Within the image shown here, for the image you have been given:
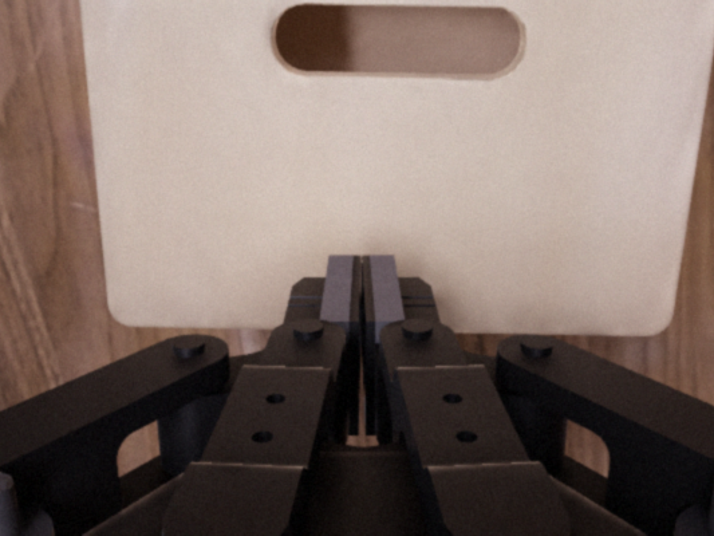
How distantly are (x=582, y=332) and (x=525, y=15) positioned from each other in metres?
0.083

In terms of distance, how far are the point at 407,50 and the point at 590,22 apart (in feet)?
0.359

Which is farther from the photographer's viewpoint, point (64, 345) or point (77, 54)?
point (64, 345)

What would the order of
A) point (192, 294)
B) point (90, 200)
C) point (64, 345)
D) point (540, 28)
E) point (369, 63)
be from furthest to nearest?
point (64, 345)
point (90, 200)
point (369, 63)
point (192, 294)
point (540, 28)

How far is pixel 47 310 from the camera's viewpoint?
0.349m

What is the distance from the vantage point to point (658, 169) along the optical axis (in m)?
0.212

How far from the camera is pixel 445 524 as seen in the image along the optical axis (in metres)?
0.080

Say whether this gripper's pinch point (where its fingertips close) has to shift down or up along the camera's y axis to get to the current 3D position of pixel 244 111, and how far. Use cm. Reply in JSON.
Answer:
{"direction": "up", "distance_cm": 4.7}

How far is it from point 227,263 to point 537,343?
11.0 cm

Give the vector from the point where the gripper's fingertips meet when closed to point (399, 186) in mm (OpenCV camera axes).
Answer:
(10, -29, 38)

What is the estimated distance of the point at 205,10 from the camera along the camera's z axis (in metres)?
0.200

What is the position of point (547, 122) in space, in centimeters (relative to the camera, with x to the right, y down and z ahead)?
(4.6, -3.5, 20.8)

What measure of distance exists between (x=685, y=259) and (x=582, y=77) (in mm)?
159

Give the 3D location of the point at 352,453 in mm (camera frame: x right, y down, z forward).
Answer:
(0, 23, 107)

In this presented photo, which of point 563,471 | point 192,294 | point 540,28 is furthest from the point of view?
point 192,294

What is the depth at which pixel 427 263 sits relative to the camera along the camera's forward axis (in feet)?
0.725

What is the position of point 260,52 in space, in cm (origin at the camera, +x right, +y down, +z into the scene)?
(-2.3, -5.1, 20.3)

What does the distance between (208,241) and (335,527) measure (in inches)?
5.35

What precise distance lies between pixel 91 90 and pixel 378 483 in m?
0.142

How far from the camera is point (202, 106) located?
208 millimetres

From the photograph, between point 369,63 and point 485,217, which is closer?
point 485,217

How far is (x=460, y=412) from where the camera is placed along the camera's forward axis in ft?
0.343

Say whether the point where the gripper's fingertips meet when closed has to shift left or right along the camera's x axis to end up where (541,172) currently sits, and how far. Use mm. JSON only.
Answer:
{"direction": "right", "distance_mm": 45}

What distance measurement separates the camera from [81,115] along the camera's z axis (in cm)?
32.1

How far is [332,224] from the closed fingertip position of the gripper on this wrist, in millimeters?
46

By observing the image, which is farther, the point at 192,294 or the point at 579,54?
the point at 192,294

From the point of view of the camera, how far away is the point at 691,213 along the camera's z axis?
0.331 meters
